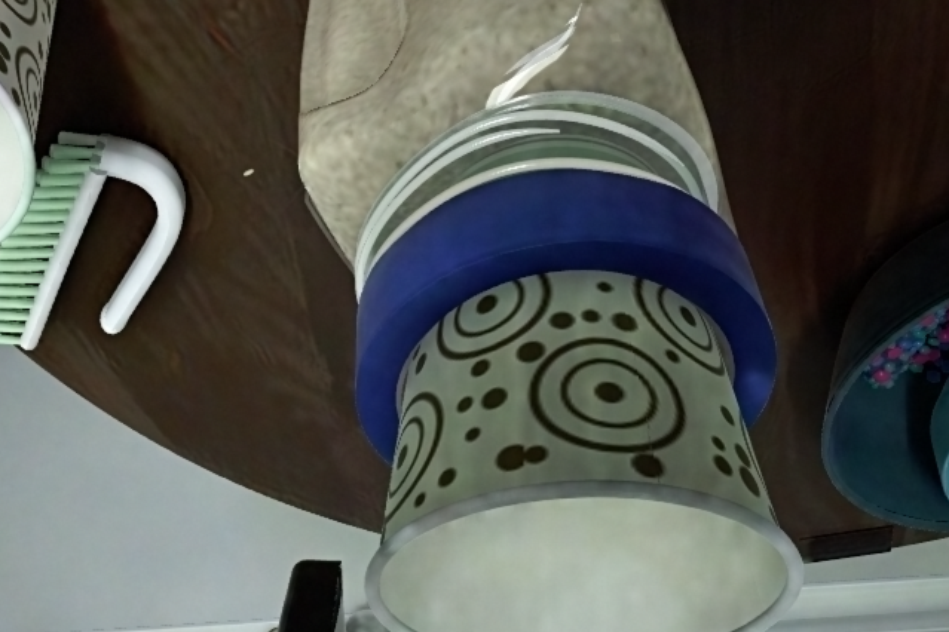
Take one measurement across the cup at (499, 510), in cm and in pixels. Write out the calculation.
Actual size ≈ 7.8 cm
Edge pixels: (369, 561), (742, 417)
Apparent size = sqrt((742 - 369)^2 + (561 - 417)^2) = 400 px
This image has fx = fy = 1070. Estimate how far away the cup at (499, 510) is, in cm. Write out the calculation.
Depth = focal length * actual size / apparent size = 1070 * 7.8 / 400 = 20.9 cm
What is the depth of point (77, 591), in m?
1.136
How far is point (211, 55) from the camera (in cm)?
38.4
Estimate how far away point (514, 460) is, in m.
0.194
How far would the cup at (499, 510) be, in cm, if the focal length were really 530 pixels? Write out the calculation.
Depth = focal length * actual size / apparent size = 530 * 7.8 / 400 = 10.3 cm
